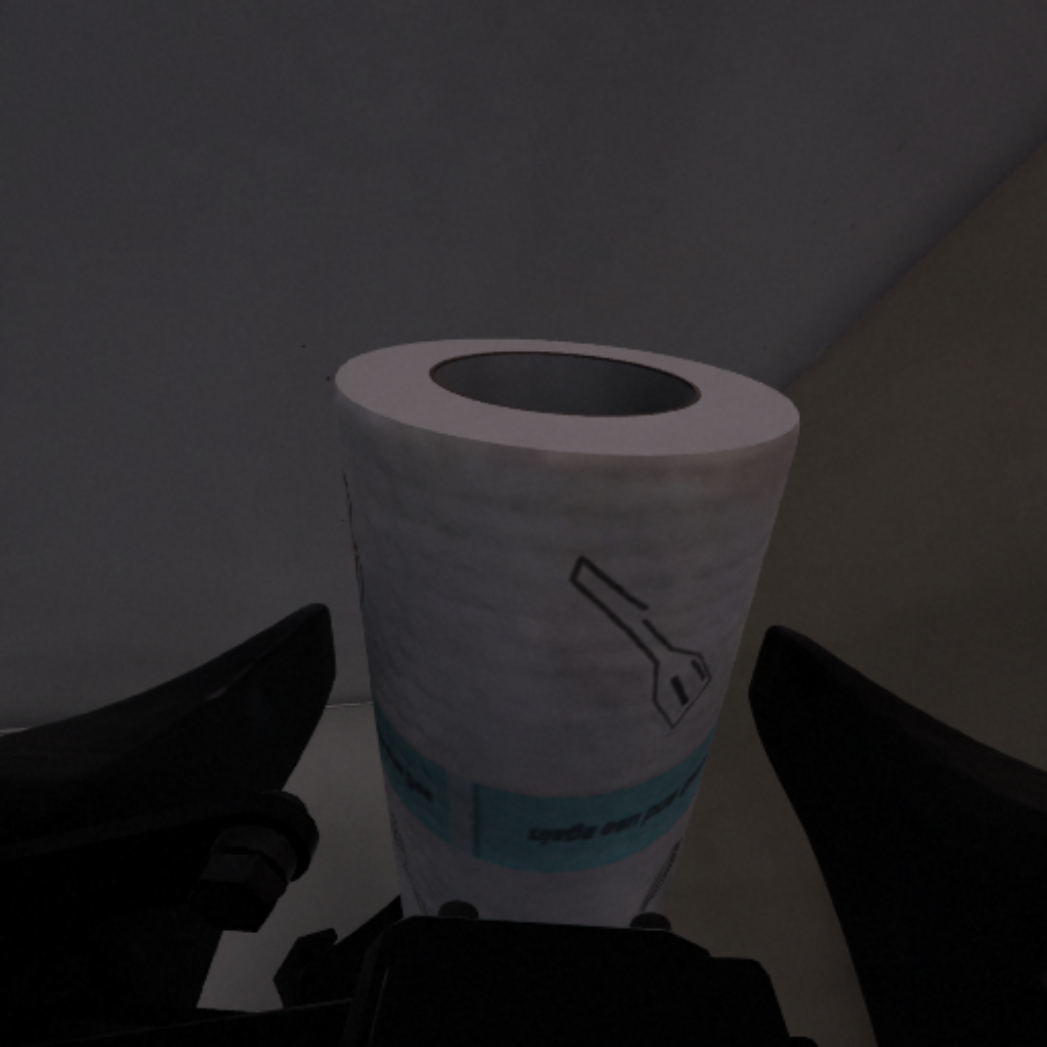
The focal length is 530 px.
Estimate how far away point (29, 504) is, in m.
0.40
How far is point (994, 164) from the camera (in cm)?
36.1
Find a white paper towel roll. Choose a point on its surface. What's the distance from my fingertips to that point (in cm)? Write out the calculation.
Where the fingertips would meet: pixel (540, 651), depth ≈ 12.4 cm
White paper towel roll: pixel (528, 718), depth ≈ 8.1 cm
Forward = object depth − fingertip depth = 8.1 − 12.4 = -4.3 cm
Right of the fingertips ≈ -0.3 cm
Down from the fingertips ≈ 0.0 cm
Distance = √(forward² + right² + down²) = √((-4.3)² + (-0.3)² + 0.0²) = 4.3 cm
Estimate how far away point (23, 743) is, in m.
0.07
